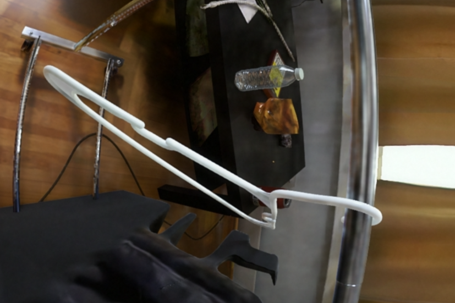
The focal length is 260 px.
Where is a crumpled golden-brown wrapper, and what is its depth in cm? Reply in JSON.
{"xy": [279, 112], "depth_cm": 78.1}
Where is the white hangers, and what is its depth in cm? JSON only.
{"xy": [64, 84], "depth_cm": 16.1}
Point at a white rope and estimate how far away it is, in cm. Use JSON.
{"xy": [212, 4], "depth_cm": 56.8}
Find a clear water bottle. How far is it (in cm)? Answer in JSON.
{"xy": [262, 80], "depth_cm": 66.3}
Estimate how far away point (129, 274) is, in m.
0.315
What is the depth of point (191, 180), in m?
0.321
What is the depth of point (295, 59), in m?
1.093
